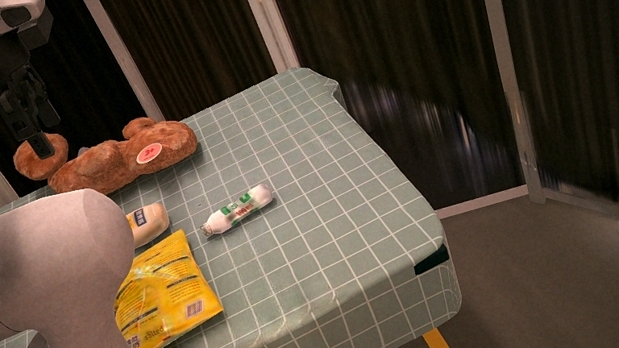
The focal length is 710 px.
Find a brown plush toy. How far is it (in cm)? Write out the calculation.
Position in the image: (109, 162)
Edges: (19, 172), (196, 145)
Apparent size = √((196 − 19)² + (172 − 145)²) = 179 px
True size ≈ 35.2 cm
Distance = focal length × true size / apparent size = 710 × 35.2 / 179 = 139.6 cm
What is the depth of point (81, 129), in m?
1.931
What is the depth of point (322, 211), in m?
1.166
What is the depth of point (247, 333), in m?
1.006
